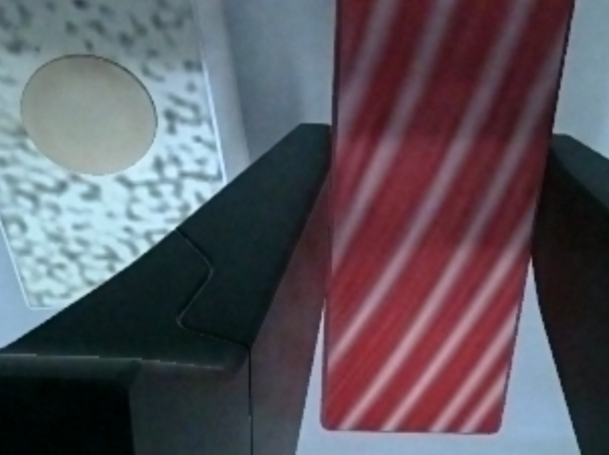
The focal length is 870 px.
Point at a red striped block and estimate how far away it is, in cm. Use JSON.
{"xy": [409, 197], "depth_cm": 10.1}
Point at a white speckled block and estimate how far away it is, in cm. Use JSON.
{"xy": [92, 85], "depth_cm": 12.3}
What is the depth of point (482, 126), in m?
0.097
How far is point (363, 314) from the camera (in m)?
0.109
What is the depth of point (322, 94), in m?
0.150
